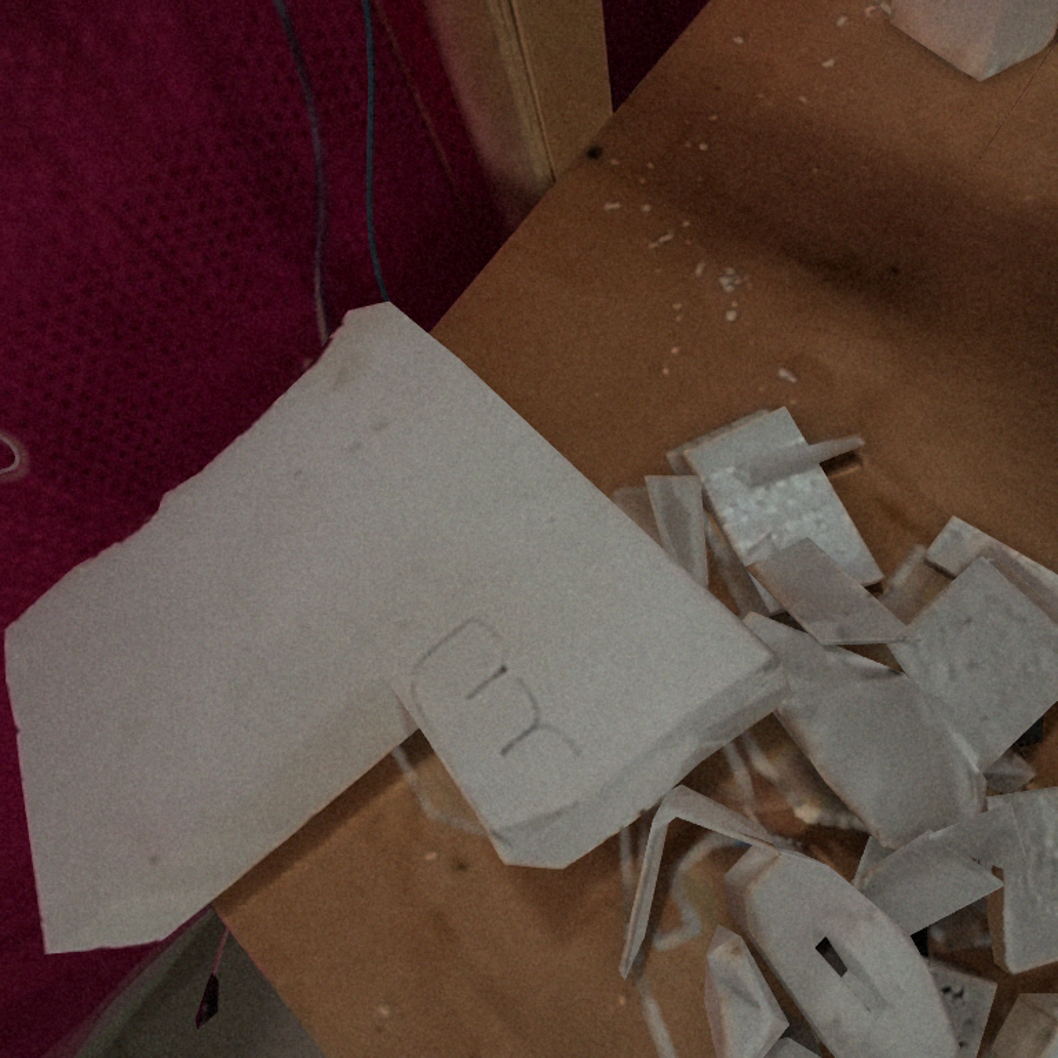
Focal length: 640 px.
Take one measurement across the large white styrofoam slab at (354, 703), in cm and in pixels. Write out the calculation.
True size ~ 26.2 cm
Opposite edges: (88, 950), (592, 483)
Size in the image = sqrt((592 - 88)**2 + (950 - 483)**2) = 687 px
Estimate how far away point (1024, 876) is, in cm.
20.8
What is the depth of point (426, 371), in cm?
27.8
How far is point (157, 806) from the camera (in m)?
0.24
